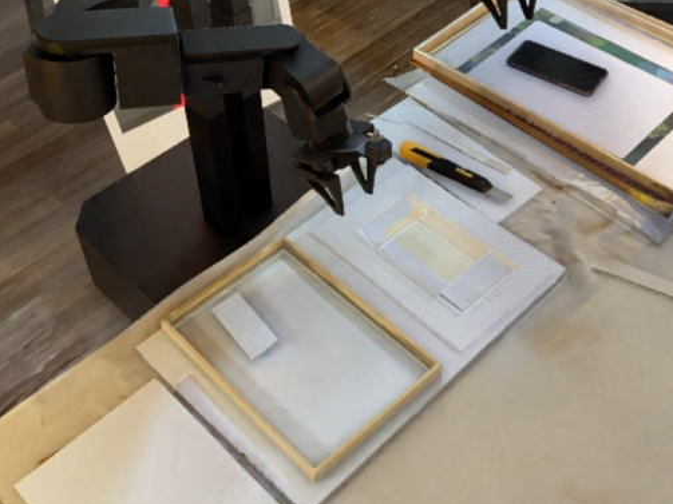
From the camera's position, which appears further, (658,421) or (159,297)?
(159,297)

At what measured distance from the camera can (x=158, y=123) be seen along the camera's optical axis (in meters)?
2.47

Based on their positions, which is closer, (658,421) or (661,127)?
(658,421)

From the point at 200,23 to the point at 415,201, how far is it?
614mm

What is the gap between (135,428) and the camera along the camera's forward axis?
3.353 ft

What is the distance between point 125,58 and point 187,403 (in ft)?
1.37

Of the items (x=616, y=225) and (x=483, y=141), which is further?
(x=483, y=141)

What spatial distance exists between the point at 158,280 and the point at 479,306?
100.1 cm

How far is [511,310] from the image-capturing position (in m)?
1.15

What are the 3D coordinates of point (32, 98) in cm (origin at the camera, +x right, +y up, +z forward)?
(-36.7, 18.6, 105.7)

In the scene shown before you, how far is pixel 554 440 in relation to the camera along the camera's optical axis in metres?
1.04

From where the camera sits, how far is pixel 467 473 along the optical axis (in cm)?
101.6

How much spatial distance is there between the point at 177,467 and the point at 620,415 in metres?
0.51

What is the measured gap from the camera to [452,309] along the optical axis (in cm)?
115.2

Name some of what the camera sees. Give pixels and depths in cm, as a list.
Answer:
- small mat (471, 272): 119.1 cm

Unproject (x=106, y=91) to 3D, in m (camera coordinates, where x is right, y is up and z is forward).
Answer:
(-0.278, 0.194, 1.062)

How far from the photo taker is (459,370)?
3.598 ft

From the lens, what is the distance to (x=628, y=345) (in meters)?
1.12
